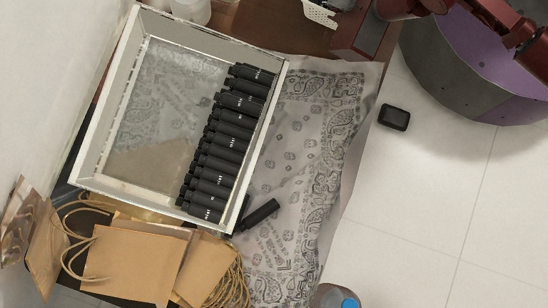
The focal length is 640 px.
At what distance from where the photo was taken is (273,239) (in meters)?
1.179

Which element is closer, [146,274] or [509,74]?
[146,274]

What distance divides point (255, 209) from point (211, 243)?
118 mm

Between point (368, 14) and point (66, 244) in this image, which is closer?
point (368, 14)

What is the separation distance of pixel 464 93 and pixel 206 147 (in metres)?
0.679

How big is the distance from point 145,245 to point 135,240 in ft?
0.065

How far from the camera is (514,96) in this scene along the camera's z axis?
1.381 meters

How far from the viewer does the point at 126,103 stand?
3.915 feet

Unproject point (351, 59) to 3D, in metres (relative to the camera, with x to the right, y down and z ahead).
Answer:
(0.124, -0.151, 1.018)

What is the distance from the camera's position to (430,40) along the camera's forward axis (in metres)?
1.441

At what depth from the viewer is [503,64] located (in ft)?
4.519

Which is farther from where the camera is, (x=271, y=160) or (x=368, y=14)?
(x=271, y=160)

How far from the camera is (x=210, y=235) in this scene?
3.657ft

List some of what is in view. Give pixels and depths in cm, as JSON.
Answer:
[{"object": "brown paper bags", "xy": [44, 255], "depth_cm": 106.6}, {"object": "white plastic basket", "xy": [330, 23], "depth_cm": 116.9}, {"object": "brown paper bag", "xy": [115, 254], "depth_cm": 104.9}]

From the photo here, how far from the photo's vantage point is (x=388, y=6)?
90.5 centimetres

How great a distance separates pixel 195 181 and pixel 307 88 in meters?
0.282

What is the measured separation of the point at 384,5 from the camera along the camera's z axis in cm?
91.3

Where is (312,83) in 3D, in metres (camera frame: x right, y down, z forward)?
(0.073, -0.134, 1.215)
